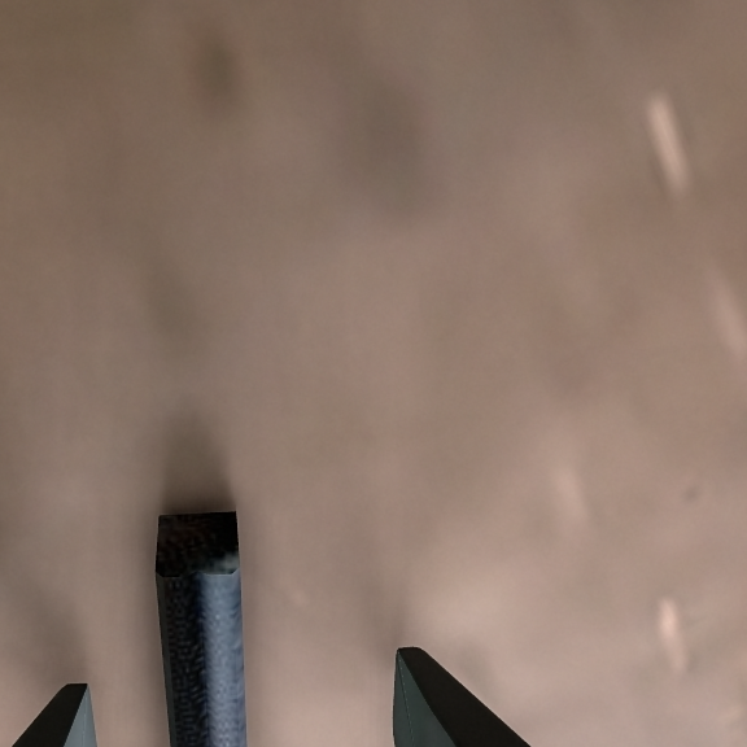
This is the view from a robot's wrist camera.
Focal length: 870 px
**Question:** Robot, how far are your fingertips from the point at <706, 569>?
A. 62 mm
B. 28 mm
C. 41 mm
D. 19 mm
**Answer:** A

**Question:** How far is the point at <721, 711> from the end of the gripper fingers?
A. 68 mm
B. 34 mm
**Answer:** A

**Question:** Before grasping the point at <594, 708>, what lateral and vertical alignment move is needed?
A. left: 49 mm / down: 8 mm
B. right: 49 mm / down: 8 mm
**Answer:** B

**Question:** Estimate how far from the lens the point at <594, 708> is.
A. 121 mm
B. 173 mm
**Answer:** A

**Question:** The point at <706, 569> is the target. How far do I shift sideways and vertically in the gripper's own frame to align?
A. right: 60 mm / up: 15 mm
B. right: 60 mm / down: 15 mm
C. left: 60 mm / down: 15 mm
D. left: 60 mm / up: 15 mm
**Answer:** A

